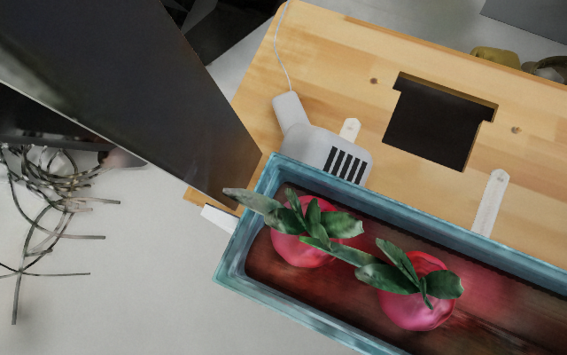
Compute the depth difference, the surface at (335, 58) minus the surface at (143, 79).
[A] 883 millimetres [B] 284 millimetres [C] 501 millimetres

[B] 284 millimetres

Estimate how far from the lens the radish located at (408, 281) is.
[A] 717 millimetres [B] 363 millimetres [C] 259 millimetres [D] 511 millimetres

[C] 259 millimetres

Find the distance between the surface at (402, 102) and the camera.
[A] 617 millimetres [B] 292 millimetres

[A] 617 millimetres

Tell me the distance between the surface at (174, 262) and the radish located at (408, 281).
[A] 2381 millimetres [B] 1446 millimetres [C] 3922 millimetres [D] 878 millimetres

[D] 878 millimetres

2000 millimetres: is the surface at (213, 251) farther than that from the camera?
[A] Yes [B] No

[B] No

Between the surface at (143, 79) and the surface at (402, 102), what's the distance?
[A] 464 millimetres [B] 937 millimetres

[A] 464 millimetres

How far back is the surface at (174, 262) relative to the surface at (507, 68), as seen by the camera?
[A] 569 millimetres [B] 1850 millimetres [C] 1026 millimetres [D] 3333 millimetres

[A] 569 millimetres

From where this photo was taken, how far away is the surface at (177, 250)?
[A] 1612 millimetres [B] 1060 millimetres

[B] 1060 millimetres

